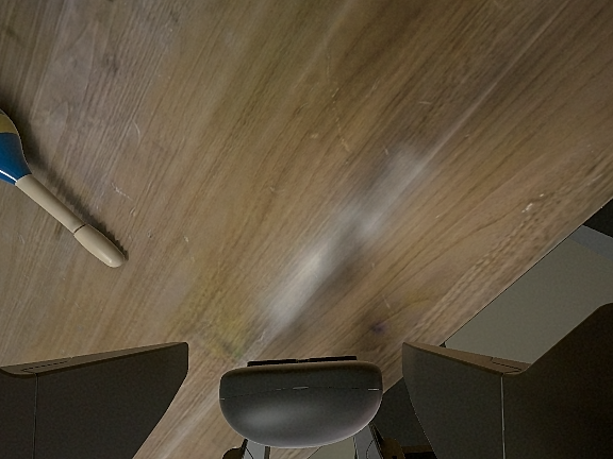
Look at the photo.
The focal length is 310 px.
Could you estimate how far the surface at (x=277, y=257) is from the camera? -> roughly 268mm
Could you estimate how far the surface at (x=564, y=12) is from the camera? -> roughly 179mm
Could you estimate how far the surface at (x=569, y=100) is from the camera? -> roughly 189mm
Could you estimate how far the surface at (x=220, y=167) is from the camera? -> roughly 258mm
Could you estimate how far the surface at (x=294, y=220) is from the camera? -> roughly 255mm
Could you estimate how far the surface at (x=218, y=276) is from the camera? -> roughly 287mm
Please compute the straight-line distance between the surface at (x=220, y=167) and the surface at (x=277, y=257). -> roughly 87mm
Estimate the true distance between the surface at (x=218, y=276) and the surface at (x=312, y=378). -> roughly 230mm
